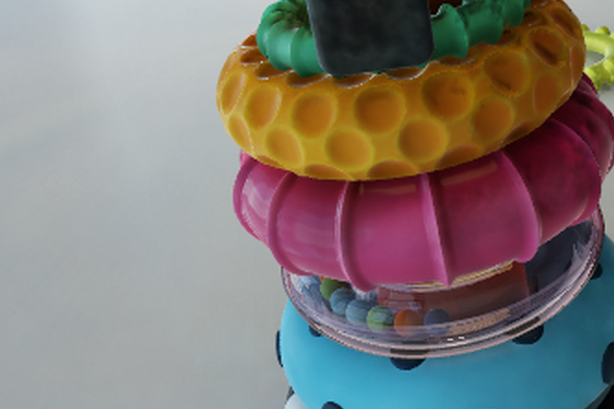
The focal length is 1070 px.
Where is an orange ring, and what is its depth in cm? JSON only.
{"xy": [437, 111], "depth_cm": 21.7}
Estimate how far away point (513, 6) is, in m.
0.235
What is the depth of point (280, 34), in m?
0.235
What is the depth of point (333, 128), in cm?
21.9
